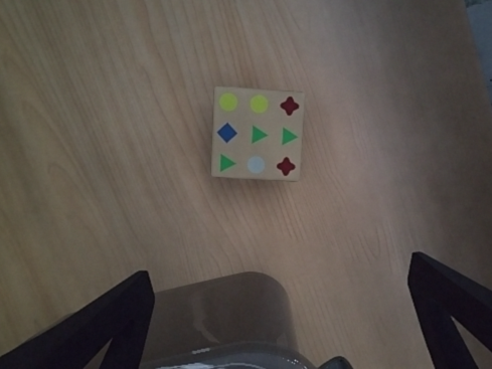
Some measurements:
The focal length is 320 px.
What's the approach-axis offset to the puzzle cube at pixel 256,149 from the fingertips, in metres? 0.101
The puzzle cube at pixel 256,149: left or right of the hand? left
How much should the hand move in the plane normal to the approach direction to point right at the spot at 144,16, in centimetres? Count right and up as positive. (-10.0, 7.9)
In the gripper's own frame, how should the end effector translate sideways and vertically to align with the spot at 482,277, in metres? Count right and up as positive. (0.173, -0.121)
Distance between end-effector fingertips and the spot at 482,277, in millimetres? 242
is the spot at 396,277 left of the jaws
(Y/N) N
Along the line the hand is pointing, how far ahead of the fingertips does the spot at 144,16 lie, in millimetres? 189
